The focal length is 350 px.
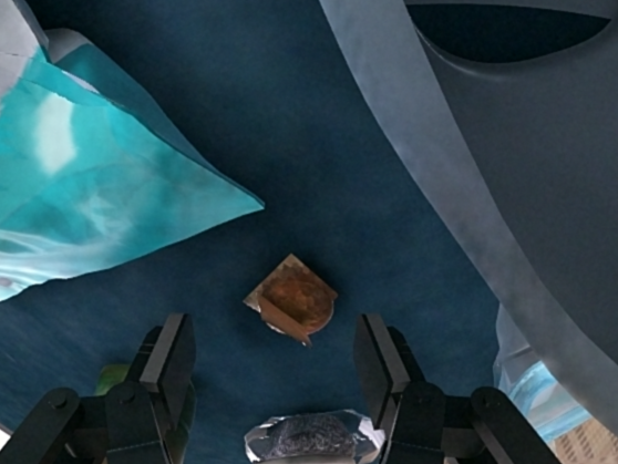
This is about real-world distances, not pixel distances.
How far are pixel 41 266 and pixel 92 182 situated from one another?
41 mm

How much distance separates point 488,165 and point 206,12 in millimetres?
84

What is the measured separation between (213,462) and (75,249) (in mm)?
306

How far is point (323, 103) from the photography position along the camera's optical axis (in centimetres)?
9.8

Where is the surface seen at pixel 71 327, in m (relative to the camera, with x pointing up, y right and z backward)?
(-0.054, -0.127, -0.151)

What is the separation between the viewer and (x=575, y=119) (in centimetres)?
7.8

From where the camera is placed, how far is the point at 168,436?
14.0cm

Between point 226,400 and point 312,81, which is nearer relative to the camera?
point 312,81

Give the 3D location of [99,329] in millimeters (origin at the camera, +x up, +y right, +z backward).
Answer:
(-53, -108, -152)

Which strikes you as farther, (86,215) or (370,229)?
(370,229)

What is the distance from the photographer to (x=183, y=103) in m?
0.09

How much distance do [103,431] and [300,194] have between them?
0.09 meters

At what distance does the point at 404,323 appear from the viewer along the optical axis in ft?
0.53

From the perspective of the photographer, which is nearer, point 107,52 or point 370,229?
point 107,52

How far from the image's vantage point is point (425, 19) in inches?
3.33

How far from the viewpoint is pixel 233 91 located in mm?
94

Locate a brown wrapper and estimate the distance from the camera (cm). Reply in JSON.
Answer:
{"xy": [301, 306], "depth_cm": 12.6}

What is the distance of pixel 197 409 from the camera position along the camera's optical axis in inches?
8.01
